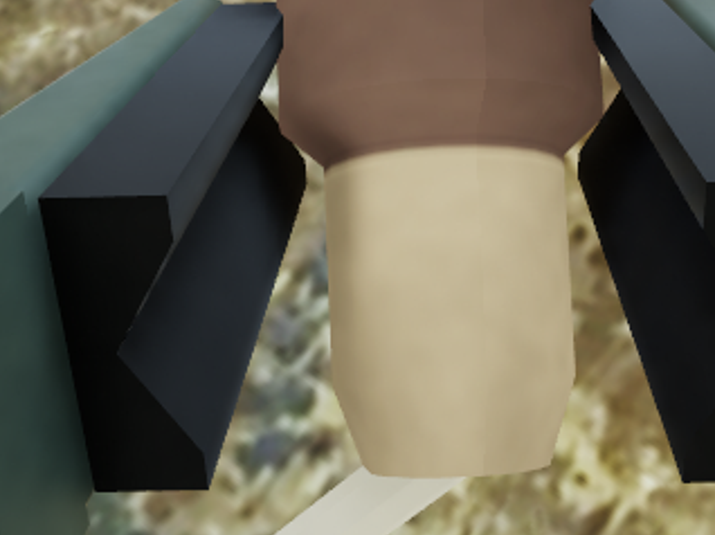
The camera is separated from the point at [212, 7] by 9.6 centimetres.
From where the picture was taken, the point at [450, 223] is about 8.4 centimetres away.
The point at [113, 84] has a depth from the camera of 7.2 centimetres.
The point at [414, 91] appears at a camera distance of 8.2 centimetres.
